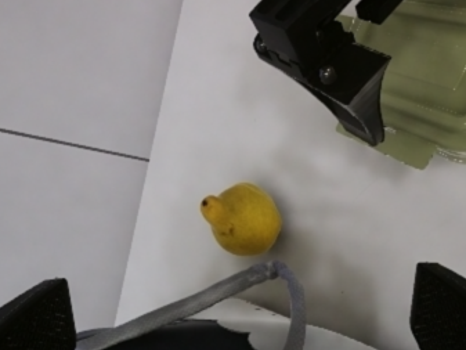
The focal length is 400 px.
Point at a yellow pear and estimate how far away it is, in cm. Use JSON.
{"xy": [242, 216], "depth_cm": 36.8}
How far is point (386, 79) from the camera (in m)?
0.290
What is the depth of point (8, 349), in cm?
8.6
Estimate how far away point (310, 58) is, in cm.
13.8
